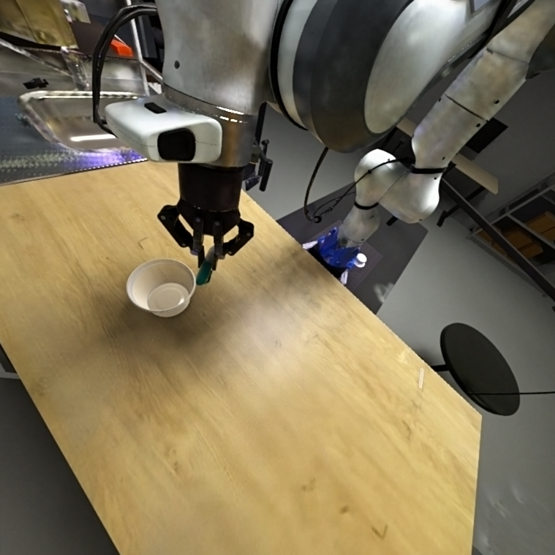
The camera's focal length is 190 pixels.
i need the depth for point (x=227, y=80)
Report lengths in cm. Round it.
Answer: 15 cm
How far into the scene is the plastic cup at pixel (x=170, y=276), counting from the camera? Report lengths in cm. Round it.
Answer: 43 cm
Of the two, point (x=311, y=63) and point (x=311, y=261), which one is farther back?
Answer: point (x=311, y=261)
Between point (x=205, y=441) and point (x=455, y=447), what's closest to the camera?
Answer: point (x=205, y=441)
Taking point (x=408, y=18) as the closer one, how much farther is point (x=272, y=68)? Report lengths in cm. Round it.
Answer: 6 cm
